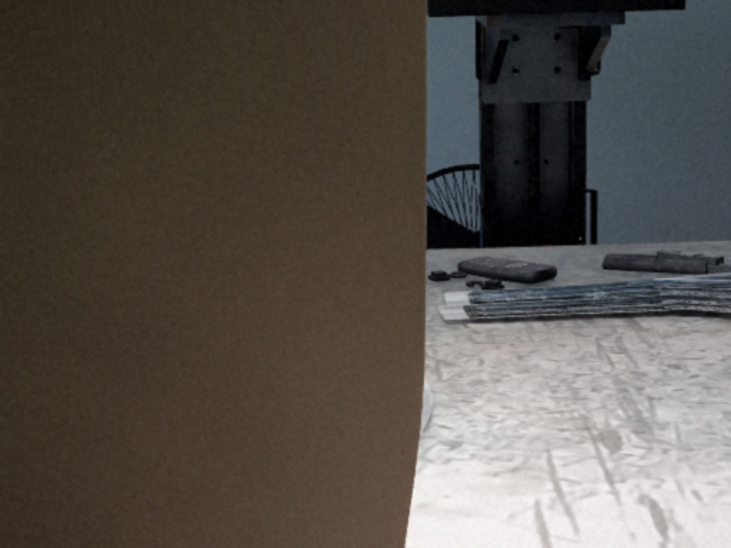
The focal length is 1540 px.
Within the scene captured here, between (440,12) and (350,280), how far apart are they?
1152 mm

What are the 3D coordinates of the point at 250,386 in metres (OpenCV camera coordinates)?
(-0.048, 0.047, 0.642)

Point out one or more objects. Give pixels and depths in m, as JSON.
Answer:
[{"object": "small black mobile phone", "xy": [536, 277], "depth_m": 1.676}, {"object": "long flat strap", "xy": [726, 284], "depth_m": 1.573}]

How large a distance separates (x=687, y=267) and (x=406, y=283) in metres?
1.126

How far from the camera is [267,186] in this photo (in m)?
0.622

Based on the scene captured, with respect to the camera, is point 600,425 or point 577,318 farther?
point 577,318

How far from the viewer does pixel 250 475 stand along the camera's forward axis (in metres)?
0.651

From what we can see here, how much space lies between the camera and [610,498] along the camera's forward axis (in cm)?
104.3

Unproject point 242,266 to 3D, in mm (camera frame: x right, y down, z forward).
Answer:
(-51, -3, 630)

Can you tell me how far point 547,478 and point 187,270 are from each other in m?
0.522

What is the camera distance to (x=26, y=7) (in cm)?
59.7

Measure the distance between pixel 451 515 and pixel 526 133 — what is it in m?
1.104

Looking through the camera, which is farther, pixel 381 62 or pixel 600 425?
pixel 600 425

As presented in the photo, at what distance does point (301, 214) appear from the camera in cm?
62.6

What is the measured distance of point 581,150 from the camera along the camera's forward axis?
2.024 m

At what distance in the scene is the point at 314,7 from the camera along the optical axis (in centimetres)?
60.5

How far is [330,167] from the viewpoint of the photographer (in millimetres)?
622

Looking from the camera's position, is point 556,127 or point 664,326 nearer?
point 664,326
